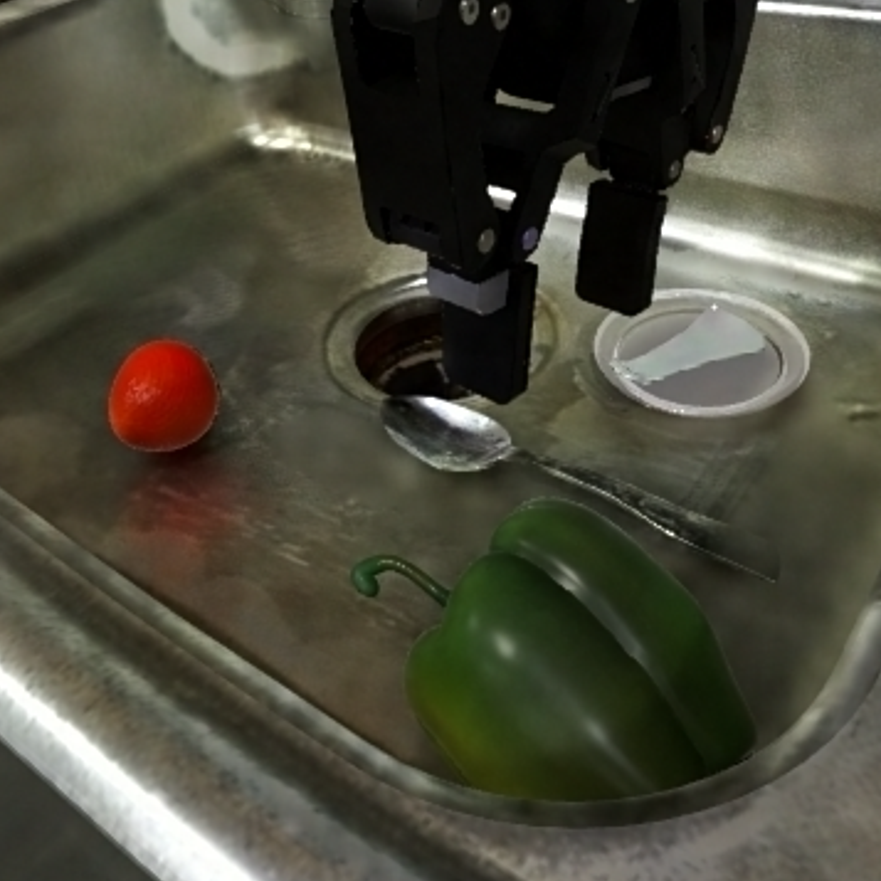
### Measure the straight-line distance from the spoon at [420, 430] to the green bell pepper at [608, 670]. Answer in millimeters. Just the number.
184

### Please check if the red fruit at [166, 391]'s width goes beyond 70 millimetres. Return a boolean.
False

